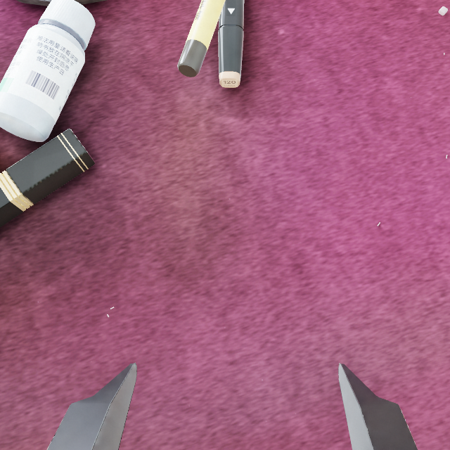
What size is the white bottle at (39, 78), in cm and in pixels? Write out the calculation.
Real span ≈ 6.6 cm
Edges: (12, 133), (66, 26)
Span in pixels = √((66 - 12)² + (133 - 26)²) = 120 px
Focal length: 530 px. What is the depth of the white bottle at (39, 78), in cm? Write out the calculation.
Distance = focal length · real span / span in pixels = 530 · 6.6 / 120 = 29.1 cm
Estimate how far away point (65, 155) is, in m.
0.279
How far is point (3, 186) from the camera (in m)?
0.274
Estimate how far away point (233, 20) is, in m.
0.308
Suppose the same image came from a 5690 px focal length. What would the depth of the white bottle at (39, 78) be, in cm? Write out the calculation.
Distance = focal length · real span / span in pixels = 5690 · 6.6 / 120 = 312.9 cm
